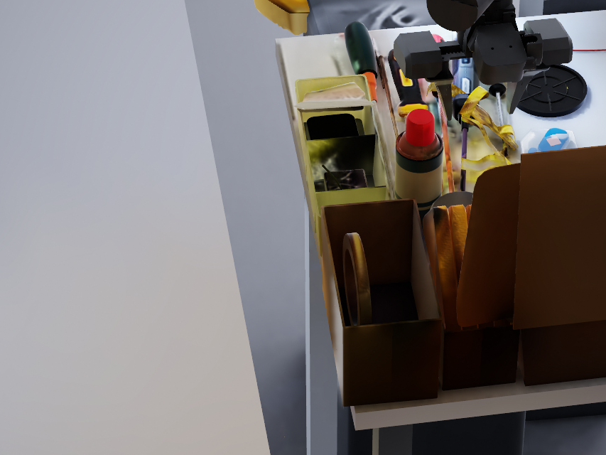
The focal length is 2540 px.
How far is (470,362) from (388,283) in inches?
6.82

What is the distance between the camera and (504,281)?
8.083 feet

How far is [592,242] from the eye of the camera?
8.026 feet

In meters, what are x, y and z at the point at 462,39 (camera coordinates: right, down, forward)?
(0.171, -0.201, 2.721)

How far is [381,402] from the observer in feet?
8.355

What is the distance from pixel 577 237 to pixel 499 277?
0.085 metres

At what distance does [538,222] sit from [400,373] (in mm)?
220

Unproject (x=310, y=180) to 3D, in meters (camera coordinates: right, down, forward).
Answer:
(0.008, -0.050, 2.737)

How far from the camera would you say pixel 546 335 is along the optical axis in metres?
2.517

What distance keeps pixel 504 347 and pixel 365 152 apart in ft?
1.133

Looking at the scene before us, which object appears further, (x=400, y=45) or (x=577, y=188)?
(x=400, y=45)

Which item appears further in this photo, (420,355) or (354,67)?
(354,67)

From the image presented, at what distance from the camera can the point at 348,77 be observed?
2831 millimetres

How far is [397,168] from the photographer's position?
103.91 inches

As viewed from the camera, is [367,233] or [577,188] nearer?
[577,188]

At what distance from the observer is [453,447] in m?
3.344

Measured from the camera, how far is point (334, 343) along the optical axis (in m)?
2.573
